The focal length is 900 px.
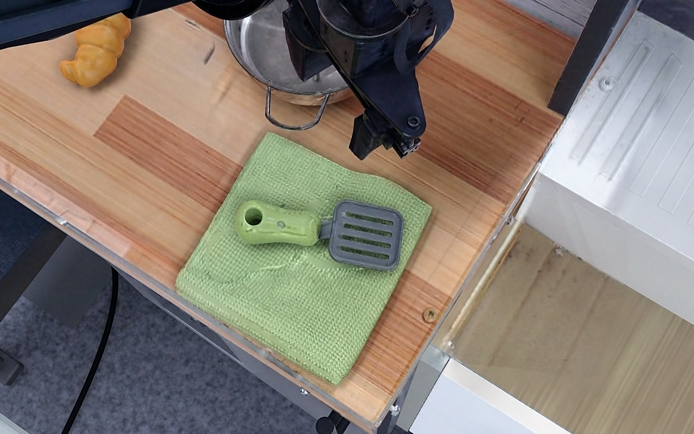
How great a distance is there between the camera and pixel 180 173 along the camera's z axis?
49.7 centimetres

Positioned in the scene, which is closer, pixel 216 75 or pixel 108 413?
pixel 216 75

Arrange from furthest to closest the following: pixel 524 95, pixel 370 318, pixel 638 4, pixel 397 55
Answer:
pixel 638 4 > pixel 524 95 > pixel 370 318 > pixel 397 55

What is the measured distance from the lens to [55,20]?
8.22 inches

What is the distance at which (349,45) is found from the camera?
37.5cm

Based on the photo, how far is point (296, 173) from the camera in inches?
19.26

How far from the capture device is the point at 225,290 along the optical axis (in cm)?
47.0

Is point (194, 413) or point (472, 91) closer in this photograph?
point (472, 91)

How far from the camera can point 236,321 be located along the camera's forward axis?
46.5 cm

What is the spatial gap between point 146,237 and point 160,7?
0.880 ft

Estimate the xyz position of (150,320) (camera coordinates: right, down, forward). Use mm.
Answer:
(-235, 124, 1083)

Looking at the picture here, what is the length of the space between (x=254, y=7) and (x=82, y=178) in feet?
0.908

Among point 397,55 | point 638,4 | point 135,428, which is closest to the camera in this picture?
point 397,55

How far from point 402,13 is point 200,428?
30.72 inches

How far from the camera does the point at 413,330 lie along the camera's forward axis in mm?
468

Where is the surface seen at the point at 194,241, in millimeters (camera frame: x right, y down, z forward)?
(-82, 13, 485)

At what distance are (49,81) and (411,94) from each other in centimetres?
23.2

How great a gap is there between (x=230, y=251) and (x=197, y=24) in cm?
14.2

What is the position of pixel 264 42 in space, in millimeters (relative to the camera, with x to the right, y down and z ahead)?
(-47, -100, 519)

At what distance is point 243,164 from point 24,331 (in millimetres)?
690

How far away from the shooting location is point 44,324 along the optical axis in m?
1.084

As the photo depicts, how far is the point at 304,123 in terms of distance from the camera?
0.505 meters
